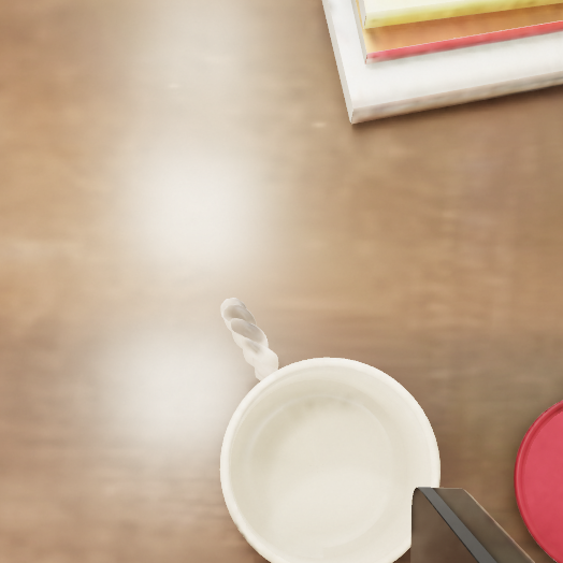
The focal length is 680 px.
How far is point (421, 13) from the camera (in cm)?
33.8
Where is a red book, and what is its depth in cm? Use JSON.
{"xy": [529, 23], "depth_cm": 34.4}
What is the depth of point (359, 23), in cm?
34.9
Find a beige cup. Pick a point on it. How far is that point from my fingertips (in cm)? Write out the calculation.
Where the fingertips would meet: at (205, 552), depth ≈ 9.8 cm
Beige cup: at (319, 474), depth ≈ 32.4 cm
Ahead = object depth - fingertip depth = 32.4 - 9.8 = 22.6 cm
Right of the fingertips ≈ 3.5 cm
Down from the fingertips ≈ 3.2 cm
Distance = sqrt(ahead^2 + right^2 + down^2) = sqrt(22.6^2 + 3.5^2 + 3.2^2) = 23.1 cm
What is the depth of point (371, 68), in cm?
35.2
